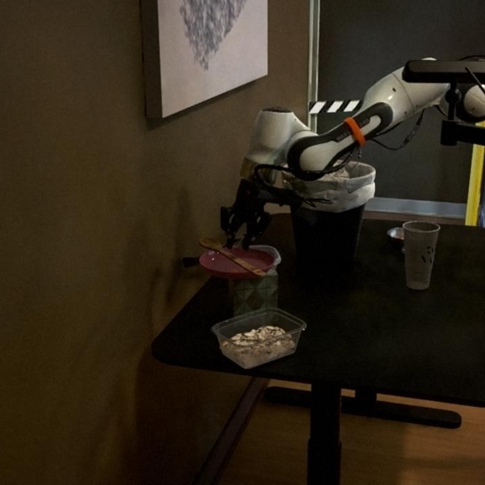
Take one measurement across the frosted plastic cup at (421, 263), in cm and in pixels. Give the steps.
Physical size ≈ 18.7 cm
Opposite edges: (421, 221), (421, 289)
Size in the image = 289 - 221 = 68 px
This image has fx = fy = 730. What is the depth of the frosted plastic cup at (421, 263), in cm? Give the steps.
Distance from the camera = focal length · physical size / size in the image = 730 · 18.7 / 68 = 200.8 cm
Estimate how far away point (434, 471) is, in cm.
236.7
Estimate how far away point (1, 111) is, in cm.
112.2
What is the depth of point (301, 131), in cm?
170.3
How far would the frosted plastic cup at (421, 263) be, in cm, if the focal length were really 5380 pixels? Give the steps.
Distance from the camera = focal length · physical size / size in the image = 5380 · 18.7 / 68 = 1479.5 cm
